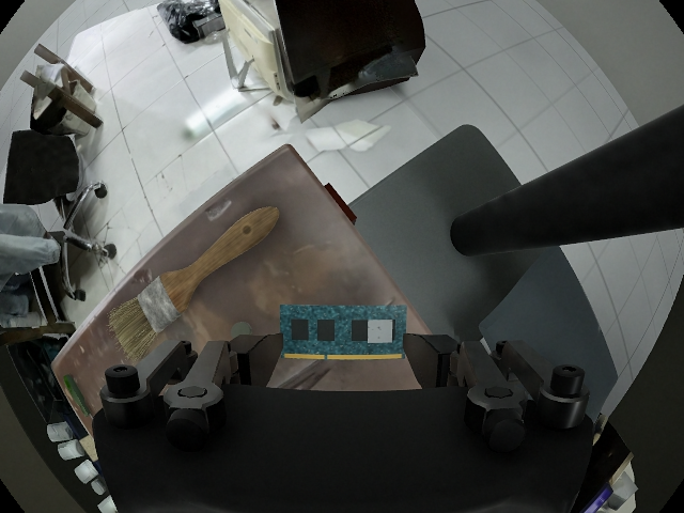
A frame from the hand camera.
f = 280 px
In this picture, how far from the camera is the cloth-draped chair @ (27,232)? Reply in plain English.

In camera coordinates, the cloth-draped chair @ (27,232) has a depth of 49.3 cm.

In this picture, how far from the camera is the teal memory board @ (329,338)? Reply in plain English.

In camera coordinates, the teal memory board @ (329,338) has a depth of 14.4 cm.

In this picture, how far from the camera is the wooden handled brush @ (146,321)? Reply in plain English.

In camera coordinates, the wooden handled brush @ (146,321) has a depth of 19.9 cm.

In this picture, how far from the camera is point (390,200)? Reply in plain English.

In camera coordinates, point (390,200) has a depth of 76.9 cm.

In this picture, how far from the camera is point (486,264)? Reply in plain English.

In camera coordinates, point (486,264) has a depth of 76.3 cm.

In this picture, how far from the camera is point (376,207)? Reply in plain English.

In camera coordinates, point (376,207) has a depth of 76.8 cm.

